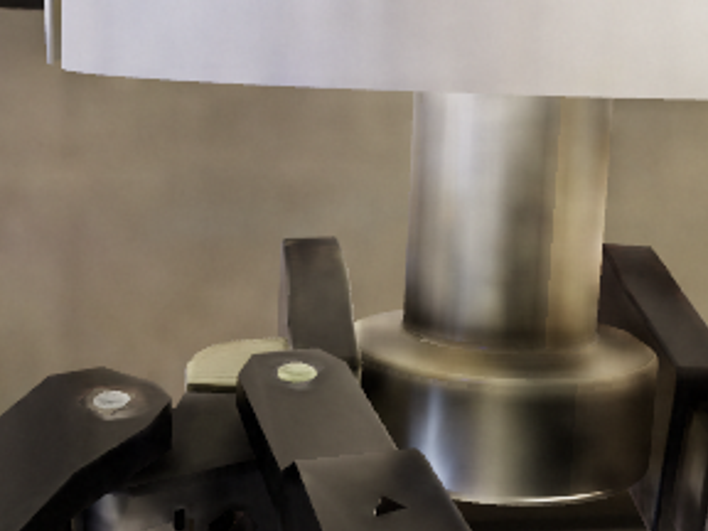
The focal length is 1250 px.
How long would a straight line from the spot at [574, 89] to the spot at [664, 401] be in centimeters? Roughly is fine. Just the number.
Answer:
6
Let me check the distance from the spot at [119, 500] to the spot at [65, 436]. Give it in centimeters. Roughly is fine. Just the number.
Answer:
1
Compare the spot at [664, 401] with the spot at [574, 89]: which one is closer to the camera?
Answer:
spot at [574, 89]
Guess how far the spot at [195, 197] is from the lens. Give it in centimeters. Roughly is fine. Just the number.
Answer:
66
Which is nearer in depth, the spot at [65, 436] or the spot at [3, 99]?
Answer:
spot at [65, 436]
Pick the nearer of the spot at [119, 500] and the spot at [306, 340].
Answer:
spot at [119, 500]
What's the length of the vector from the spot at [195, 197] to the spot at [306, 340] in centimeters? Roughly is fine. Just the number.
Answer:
53
